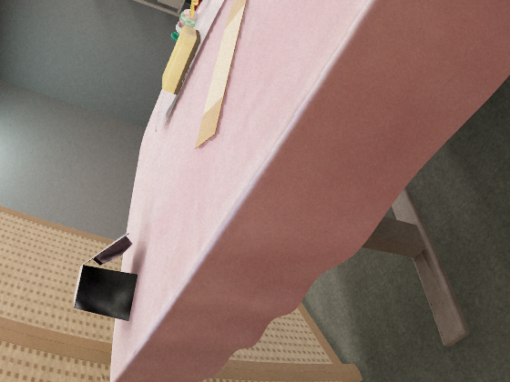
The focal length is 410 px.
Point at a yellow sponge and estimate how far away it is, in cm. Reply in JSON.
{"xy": [192, 37], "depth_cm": 66.3}
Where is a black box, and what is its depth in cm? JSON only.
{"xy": [107, 289], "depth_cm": 55.2}
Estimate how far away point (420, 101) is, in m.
0.267
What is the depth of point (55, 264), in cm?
102.1
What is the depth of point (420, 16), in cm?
22.3
